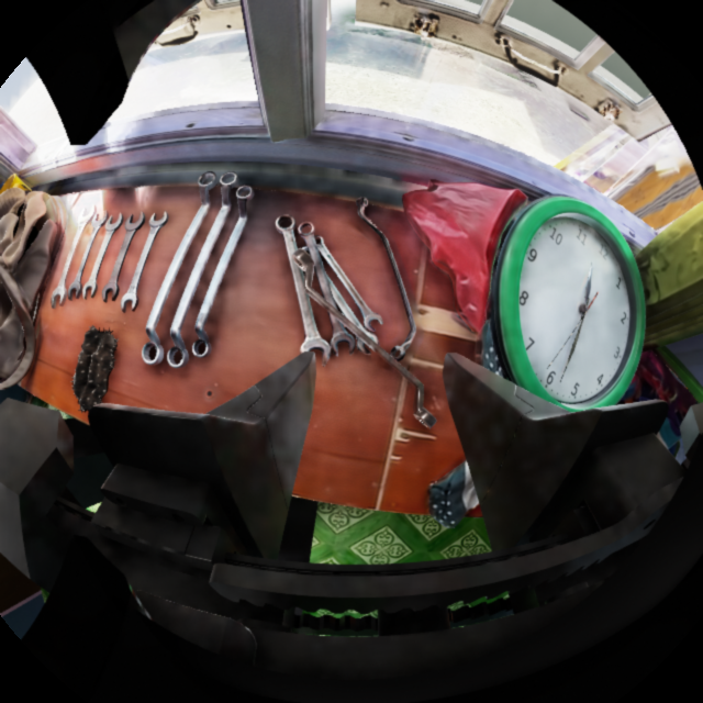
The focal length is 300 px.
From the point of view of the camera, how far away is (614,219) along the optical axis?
0.271 metres

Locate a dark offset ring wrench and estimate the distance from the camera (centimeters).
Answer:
(300, 257), 28.2 centimeters

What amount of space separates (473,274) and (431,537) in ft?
3.389

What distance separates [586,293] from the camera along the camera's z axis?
27.6 centimetres

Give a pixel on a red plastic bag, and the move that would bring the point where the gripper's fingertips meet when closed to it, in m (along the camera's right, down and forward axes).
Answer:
(456,210), offset (0.090, -0.141, 0.143)

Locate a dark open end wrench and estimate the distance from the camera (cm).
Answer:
(115, 276), 29.4 cm

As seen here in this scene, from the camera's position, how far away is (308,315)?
0.299 metres

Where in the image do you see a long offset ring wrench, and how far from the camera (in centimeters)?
(176, 263), 28.7 centimeters

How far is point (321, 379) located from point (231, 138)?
29.1 centimetres

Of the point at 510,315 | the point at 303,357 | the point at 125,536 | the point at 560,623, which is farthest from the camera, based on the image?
the point at 510,315

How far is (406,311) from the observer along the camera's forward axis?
11.92 inches

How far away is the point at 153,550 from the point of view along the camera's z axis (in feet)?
0.124

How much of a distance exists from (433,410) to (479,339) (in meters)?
0.087

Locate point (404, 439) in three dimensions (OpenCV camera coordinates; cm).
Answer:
(5.4, 8.9, 29.3)

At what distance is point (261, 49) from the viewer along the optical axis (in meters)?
0.150

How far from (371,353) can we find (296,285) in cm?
10.4

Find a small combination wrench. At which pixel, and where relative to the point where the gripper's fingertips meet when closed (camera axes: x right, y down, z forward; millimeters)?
[364,309], offset (2, -48, 191)

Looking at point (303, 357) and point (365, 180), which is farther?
point (365, 180)

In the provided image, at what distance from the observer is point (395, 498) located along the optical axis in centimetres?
28.4

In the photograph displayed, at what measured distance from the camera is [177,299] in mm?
300

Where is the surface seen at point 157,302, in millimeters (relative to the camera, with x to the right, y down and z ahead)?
(-206, -52, 274)

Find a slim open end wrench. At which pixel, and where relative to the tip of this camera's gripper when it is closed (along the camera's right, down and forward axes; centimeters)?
[98,224], offset (-37.7, -18.8, 18.7)
